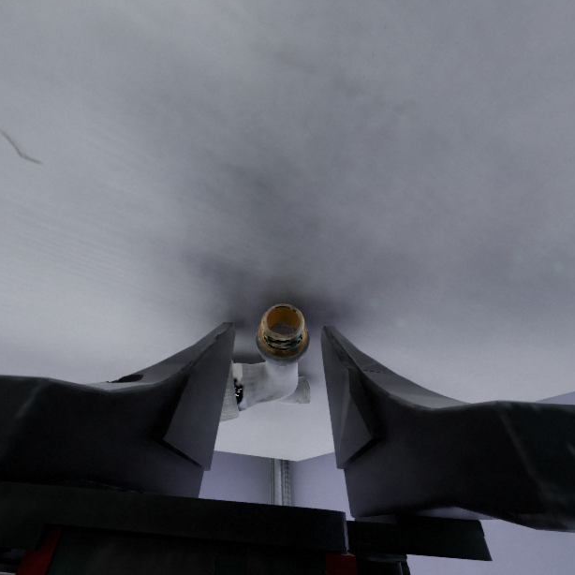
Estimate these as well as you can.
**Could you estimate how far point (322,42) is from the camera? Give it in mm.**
That's 68 millimeters.

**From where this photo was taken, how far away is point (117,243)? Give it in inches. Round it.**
Its depth is about 4 inches.

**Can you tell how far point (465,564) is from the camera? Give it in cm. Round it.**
Approximately 27 centimeters.

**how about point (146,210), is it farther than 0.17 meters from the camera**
nope

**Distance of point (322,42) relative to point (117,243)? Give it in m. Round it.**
Straight line: 0.10 meters.

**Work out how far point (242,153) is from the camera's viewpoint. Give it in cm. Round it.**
Estimated at 9 centimeters.

